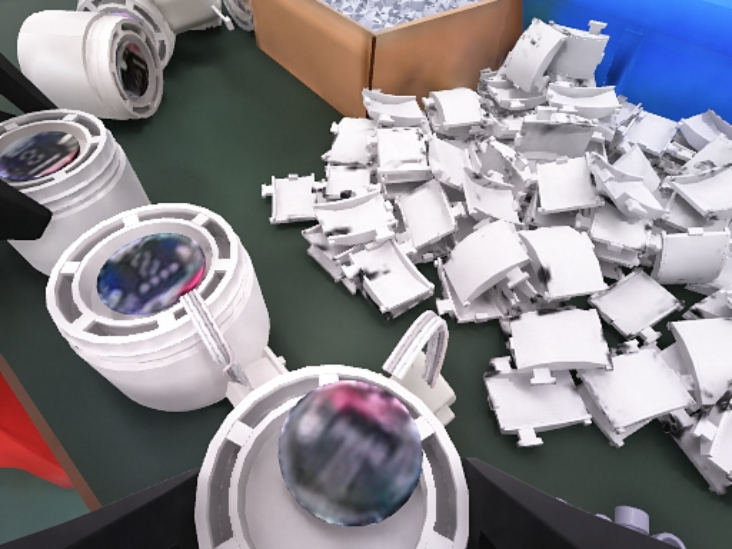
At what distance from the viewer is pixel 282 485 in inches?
3.62

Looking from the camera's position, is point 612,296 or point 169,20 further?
point 169,20

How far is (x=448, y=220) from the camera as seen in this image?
0.182 meters

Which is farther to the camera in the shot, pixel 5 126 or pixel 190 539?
pixel 5 126

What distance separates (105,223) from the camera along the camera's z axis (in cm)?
13.5

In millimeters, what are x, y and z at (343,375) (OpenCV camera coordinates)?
(-5, 23, 99)

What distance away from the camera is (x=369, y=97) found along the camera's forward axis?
9.01 inches

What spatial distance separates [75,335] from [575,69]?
0.816ft

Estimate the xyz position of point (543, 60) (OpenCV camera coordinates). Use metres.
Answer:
(0.090, -0.108, 0.218)

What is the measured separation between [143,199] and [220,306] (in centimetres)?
9.2

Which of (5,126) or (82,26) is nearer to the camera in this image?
(5,126)

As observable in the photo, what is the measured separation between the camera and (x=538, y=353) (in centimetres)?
14.7

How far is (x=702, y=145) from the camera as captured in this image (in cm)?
20.1

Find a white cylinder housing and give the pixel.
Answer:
[173, 343]

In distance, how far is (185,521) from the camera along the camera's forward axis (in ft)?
0.261

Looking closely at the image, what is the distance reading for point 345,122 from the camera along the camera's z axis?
0.225m

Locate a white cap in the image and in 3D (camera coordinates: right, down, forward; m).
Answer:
[423, 215], at (0.026, -0.026, 0.191)

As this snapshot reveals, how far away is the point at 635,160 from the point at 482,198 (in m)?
0.079

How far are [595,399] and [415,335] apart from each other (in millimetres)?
83
